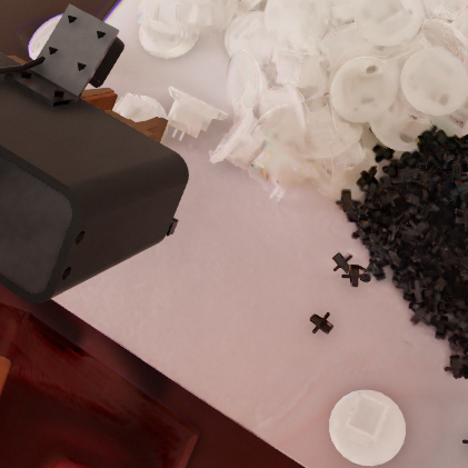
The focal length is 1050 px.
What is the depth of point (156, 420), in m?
1.124
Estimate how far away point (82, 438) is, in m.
0.996
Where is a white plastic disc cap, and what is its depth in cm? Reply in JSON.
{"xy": [240, 147], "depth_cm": 51.3}
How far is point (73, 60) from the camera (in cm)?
45.2
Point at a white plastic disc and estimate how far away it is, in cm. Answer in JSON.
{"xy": [374, 435], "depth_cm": 44.4}
